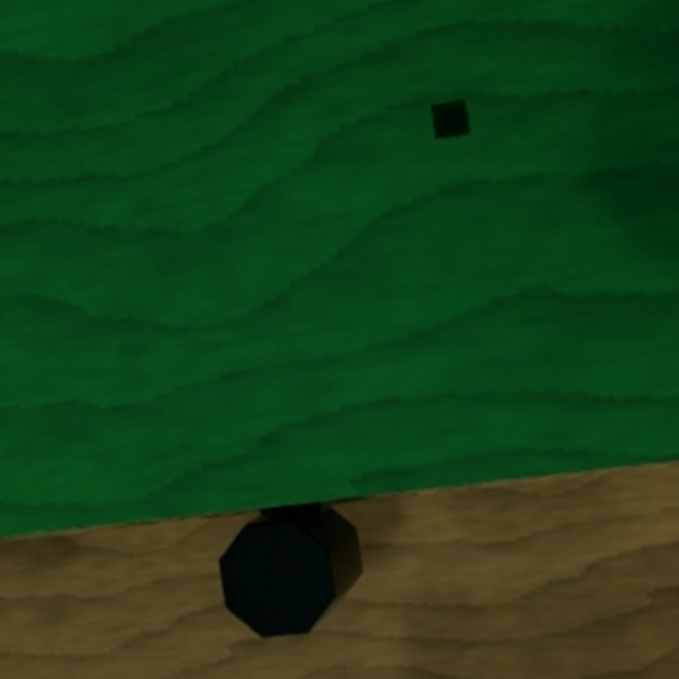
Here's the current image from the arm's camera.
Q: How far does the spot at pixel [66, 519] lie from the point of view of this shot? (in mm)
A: 154 mm
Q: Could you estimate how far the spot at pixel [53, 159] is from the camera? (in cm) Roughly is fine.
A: 15 cm
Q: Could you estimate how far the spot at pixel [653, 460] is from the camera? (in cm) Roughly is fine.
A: 14 cm
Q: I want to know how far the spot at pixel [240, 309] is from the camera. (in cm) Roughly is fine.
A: 15 cm
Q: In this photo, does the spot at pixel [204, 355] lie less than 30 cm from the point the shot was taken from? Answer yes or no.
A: Yes
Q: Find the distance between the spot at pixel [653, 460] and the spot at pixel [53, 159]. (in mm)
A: 61 mm
